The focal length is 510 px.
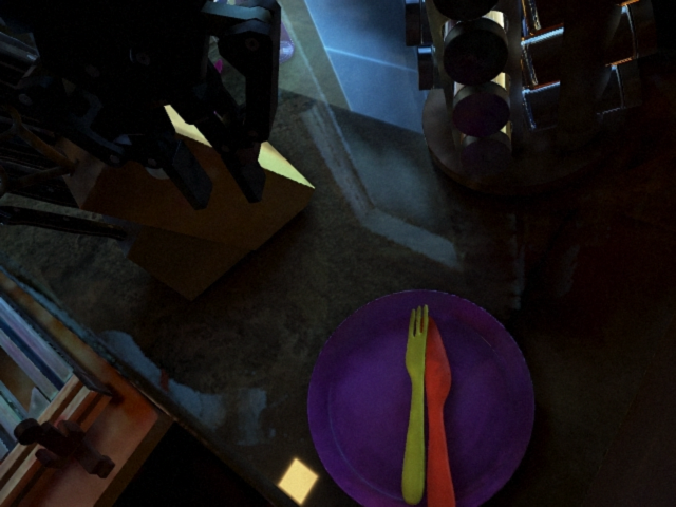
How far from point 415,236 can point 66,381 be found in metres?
0.42

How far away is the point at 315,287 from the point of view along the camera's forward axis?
52.2 cm

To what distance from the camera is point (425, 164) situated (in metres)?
0.55

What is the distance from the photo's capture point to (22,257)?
0.68m

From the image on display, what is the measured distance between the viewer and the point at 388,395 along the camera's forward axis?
447 mm

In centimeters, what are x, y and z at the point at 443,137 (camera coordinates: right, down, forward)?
(10.7, -11.8, 52.4)

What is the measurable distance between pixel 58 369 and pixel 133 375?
0.11m

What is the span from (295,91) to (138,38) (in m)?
0.46

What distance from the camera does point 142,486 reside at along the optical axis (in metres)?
1.00

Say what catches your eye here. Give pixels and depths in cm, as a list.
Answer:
- yellow green utensil (412, 356): 44.7 cm
- red knife (438, 382): 42.6 cm

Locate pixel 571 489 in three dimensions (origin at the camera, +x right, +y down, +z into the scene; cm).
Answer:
(17.1, 17.3, 37.7)

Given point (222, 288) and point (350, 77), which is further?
point (350, 77)

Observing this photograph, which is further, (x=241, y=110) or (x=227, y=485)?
(x=227, y=485)

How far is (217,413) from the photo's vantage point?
493 mm

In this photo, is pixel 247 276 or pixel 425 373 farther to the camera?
pixel 247 276

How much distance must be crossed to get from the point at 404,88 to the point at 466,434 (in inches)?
15.45

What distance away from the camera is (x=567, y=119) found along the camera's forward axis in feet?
1.43

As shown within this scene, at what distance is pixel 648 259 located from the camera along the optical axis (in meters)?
0.43
